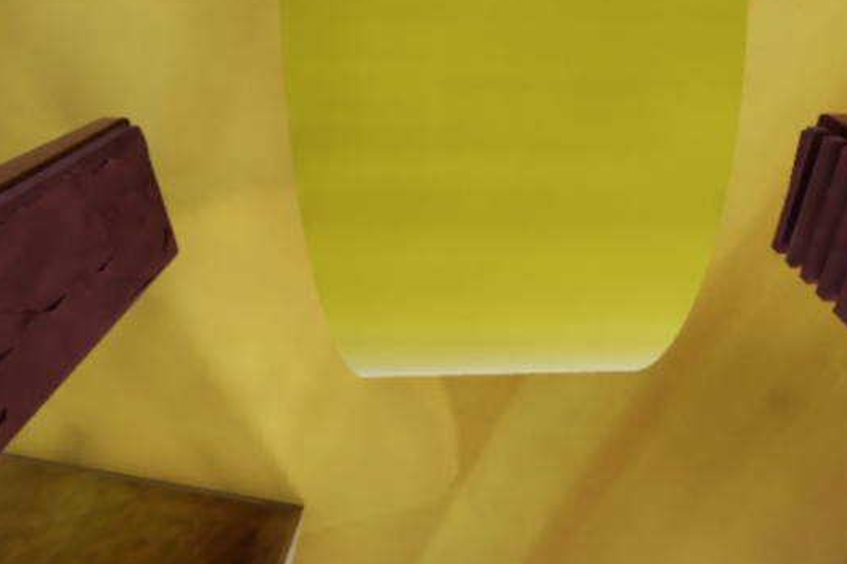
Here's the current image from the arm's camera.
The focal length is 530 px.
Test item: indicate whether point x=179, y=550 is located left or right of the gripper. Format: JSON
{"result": "left"}
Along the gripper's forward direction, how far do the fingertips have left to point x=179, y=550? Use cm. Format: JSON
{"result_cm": 4.8}
